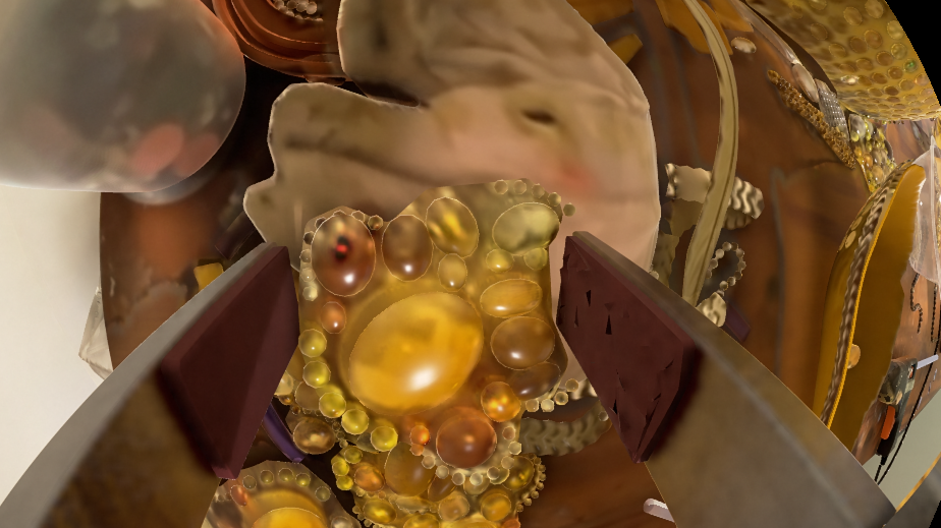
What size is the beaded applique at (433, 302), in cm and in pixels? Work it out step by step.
True span ≈ 6.2 cm
Edge pixels: (425, 466), (440, 187)
Apparent span = sqrt((440 - 425)^2 + (466 - 187)^2) = 279 px
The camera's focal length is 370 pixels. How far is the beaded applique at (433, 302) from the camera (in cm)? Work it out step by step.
Distance = focal length * true span / apparent span = 370 * 6.2 / 279 = 8.2 cm
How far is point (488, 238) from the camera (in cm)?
7.9
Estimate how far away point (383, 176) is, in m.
0.095
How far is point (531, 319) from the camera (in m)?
0.076
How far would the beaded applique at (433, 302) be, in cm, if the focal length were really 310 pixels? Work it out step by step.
Distance = focal length * true span / apparent span = 310 * 6.2 / 279 = 6.9 cm
